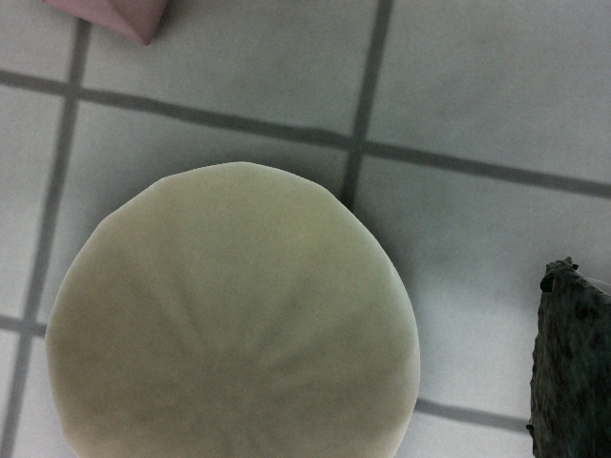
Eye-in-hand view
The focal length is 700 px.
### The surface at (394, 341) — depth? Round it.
3in

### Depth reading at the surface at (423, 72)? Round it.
4in

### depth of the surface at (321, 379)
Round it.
3in

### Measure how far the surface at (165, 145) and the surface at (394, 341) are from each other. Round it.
2in

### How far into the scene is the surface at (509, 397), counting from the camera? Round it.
4in

